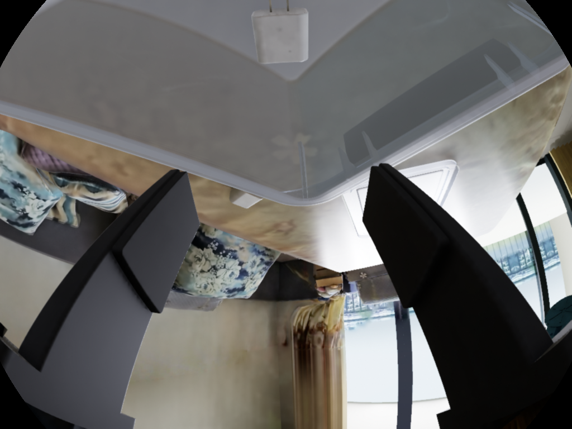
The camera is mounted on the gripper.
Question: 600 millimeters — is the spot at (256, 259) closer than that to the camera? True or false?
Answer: False.

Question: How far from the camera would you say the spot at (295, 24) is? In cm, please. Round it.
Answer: About 12 centimeters.

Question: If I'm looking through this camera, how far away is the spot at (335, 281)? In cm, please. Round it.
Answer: About 158 centimeters.

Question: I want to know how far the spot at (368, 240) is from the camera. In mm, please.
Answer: About 666 millimeters.

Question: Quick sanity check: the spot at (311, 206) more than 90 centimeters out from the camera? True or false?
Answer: False.

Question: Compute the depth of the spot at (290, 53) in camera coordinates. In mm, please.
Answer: About 141 millimeters.

